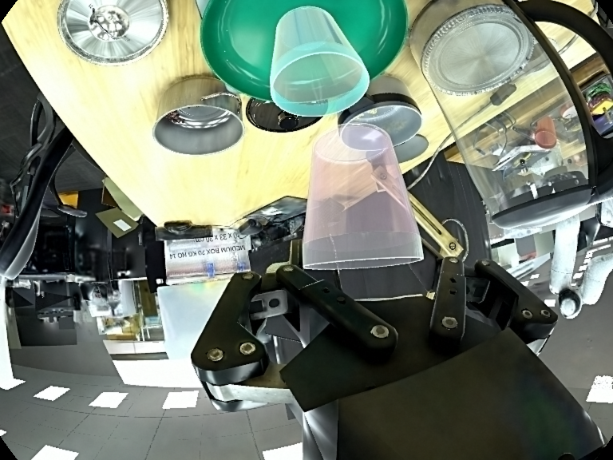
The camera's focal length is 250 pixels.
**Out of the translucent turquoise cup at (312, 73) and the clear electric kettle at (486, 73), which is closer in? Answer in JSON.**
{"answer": "clear electric kettle"}

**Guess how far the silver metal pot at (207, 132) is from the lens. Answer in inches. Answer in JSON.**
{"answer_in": 13.6}

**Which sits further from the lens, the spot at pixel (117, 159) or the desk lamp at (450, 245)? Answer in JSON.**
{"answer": "desk lamp at (450, 245)"}

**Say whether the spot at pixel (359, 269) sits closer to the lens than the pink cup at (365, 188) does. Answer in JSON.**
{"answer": false}

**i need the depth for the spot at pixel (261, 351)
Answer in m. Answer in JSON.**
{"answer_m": 0.070}

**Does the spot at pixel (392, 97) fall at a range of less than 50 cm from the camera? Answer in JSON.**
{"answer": true}

